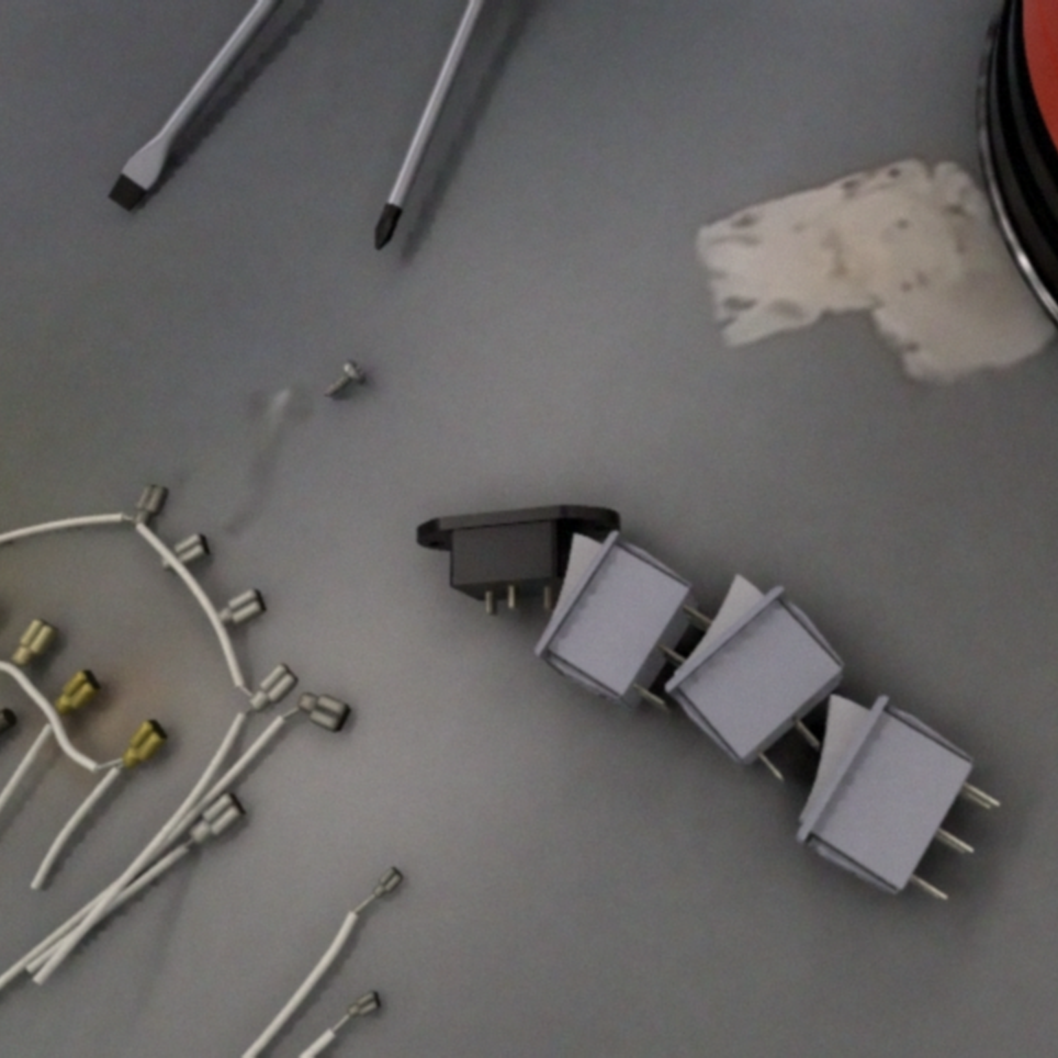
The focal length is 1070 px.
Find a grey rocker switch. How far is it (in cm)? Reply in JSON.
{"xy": [765, 651], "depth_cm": 21.0}
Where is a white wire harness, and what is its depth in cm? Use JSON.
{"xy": [280, 675], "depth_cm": 26.0}
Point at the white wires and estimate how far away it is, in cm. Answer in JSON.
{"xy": [89, 686], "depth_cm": 26.7}
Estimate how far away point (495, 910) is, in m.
0.228
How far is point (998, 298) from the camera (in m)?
0.249
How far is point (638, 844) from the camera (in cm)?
22.5
